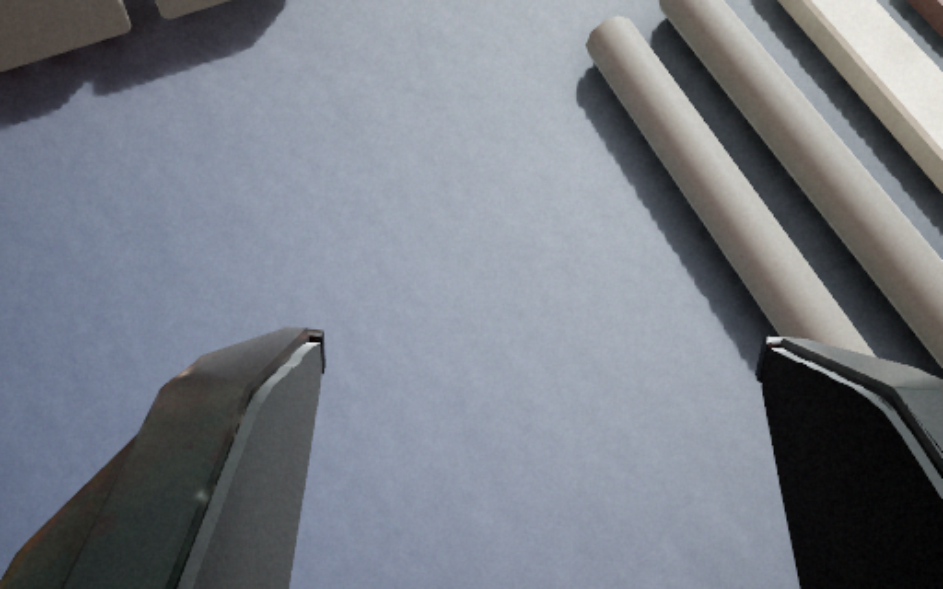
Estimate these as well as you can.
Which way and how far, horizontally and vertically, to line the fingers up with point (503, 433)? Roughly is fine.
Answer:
0 cm left and 8 cm down
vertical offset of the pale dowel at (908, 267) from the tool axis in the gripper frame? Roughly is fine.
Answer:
5 cm down
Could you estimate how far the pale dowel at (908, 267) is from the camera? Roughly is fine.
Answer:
24 cm
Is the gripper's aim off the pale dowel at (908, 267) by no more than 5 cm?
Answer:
No
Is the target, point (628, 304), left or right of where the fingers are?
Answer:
Right
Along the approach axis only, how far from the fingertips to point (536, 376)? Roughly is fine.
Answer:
11 cm
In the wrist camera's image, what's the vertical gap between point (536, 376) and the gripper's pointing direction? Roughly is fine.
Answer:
8 cm down
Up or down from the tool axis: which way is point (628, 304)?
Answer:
Down
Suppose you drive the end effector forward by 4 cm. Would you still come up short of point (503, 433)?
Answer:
Yes
